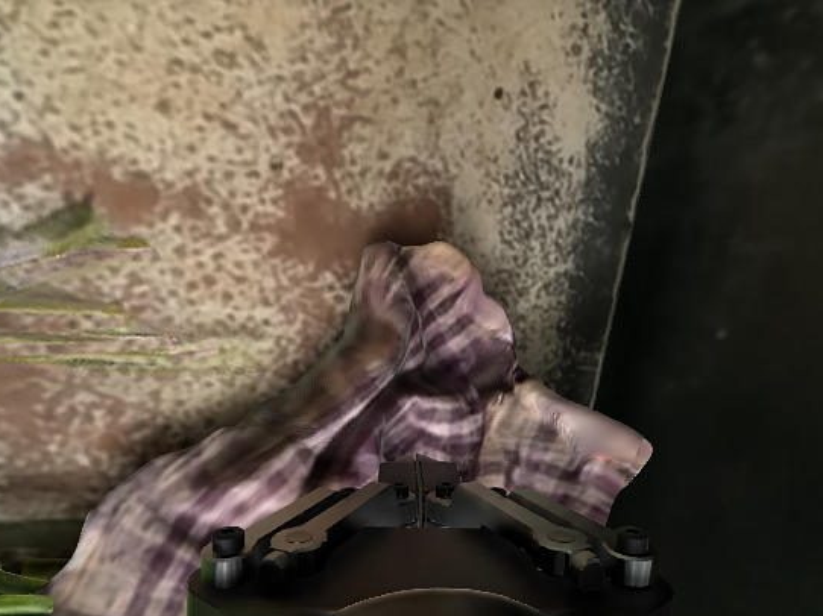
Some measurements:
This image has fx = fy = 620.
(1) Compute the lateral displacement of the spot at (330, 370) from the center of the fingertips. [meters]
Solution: 0.032 m left
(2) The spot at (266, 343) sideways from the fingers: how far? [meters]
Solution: 0.056 m left
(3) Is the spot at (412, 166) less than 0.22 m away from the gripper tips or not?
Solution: Yes
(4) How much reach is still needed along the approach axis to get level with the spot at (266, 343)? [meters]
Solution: 0.013 m
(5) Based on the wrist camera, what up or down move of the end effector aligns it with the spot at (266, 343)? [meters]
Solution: 0.042 m up
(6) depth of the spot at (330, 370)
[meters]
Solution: 0.241 m
